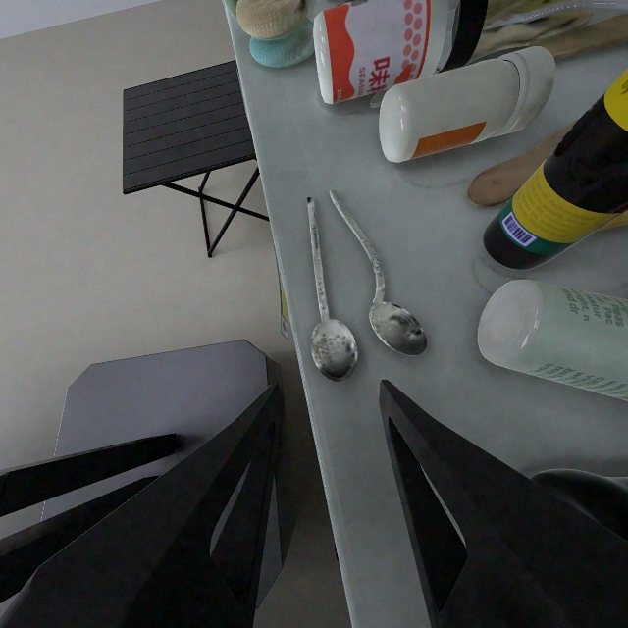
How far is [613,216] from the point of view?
12.2 cm

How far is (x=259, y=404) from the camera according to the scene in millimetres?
84

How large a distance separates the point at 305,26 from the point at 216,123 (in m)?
0.630

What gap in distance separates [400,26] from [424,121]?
97 mm

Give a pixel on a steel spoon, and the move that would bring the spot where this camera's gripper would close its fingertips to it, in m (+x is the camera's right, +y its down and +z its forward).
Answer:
[412,340], offset (0.061, -0.018, 0.055)

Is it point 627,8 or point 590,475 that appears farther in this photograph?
point 627,8

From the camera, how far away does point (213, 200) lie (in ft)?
2.837

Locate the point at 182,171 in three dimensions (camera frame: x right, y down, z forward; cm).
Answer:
(-39.0, -42.2, 69.6)

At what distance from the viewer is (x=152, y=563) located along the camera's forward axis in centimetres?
3.5

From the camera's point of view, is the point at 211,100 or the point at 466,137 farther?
the point at 211,100

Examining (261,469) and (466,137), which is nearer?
(261,469)

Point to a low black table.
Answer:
(196, 116)

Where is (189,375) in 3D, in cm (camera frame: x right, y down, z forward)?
(-36.3, 17.9, 68.8)

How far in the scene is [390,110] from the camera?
19.4 cm

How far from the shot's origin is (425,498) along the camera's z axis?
3.00 inches

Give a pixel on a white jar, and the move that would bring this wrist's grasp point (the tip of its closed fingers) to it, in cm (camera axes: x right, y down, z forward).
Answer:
[441, 114], offset (9.1, -18.8, 7.4)

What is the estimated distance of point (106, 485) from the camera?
61.0 cm

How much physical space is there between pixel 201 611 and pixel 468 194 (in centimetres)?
26.9

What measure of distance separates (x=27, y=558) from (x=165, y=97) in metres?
1.207

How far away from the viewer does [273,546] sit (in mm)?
542
